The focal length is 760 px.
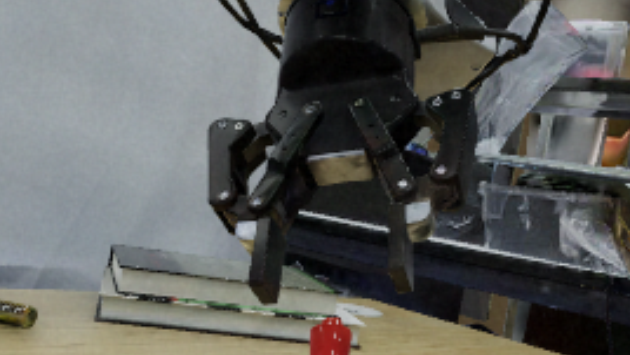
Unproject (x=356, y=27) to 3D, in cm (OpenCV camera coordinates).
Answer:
(2.2, -7.7, 39.8)

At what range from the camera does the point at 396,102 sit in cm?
39.0

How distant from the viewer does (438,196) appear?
0.35 meters

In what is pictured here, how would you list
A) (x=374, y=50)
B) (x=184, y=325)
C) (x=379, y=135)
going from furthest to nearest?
(x=184, y=325) > (x=374, y=50) > (x=379, y=135)

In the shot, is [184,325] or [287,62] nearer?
[287,62]

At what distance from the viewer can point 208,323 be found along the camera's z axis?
32.80 inches

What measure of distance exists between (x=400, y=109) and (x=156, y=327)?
514 millimetres

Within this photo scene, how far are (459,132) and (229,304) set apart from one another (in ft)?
1.77

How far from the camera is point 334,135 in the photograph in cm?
38.8

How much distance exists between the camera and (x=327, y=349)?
1.046ft

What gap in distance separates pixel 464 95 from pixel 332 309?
1.775 feet

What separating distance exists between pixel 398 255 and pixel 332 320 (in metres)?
0.04

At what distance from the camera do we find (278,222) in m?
0.38

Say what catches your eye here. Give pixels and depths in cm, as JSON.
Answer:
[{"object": "book", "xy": [177, 318], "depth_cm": 82.6}]

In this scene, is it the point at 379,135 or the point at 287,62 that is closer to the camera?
the point at 379,135

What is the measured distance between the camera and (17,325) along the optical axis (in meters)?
0.72

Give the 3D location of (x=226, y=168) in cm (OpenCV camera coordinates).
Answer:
(-4.3, -0.4, 39.2)

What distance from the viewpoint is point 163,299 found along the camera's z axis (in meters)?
0.82
